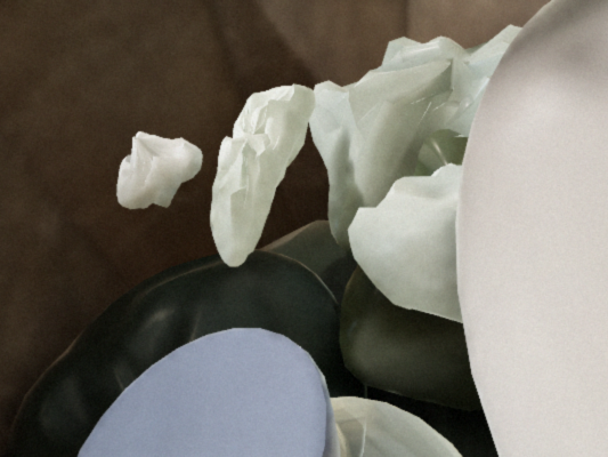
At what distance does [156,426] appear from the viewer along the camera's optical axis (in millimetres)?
67

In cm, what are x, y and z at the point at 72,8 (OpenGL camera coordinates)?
(-9.4, 8.9, -19.6)

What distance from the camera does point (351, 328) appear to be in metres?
0.120

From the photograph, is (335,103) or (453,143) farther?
(335,103)

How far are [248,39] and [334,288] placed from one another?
15.5 centimetres

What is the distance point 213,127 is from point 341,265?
12.6cm

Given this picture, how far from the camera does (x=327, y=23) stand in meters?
0.264

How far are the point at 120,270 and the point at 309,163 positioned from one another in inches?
5.31

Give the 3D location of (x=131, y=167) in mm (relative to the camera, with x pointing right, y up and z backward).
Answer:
(-48, 17, -135)

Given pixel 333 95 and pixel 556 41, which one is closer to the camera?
pixel 556 41

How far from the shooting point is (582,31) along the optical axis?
2.89 inches

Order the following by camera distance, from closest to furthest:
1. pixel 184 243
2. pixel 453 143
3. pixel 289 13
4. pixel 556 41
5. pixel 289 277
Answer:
pixel 556 41 < pixel 453 143 < pixel 289 277 < pixel 289 13 < pixel 184 243

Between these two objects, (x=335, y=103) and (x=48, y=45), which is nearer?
(x=335, y=103)

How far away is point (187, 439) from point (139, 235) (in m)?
0.203

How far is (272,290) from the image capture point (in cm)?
14.5

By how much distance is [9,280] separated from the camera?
0.165m

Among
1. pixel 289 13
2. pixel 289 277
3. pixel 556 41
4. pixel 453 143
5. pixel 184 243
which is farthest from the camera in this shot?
pixel 184 243

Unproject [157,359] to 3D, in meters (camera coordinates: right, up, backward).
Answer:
(-0.041, -0.037, -0.136)

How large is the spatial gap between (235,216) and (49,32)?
0.476 feet

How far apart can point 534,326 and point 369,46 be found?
0.254 metres

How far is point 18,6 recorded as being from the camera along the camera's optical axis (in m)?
0.179

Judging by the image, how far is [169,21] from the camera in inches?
9.33

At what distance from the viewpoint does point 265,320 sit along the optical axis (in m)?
0.136
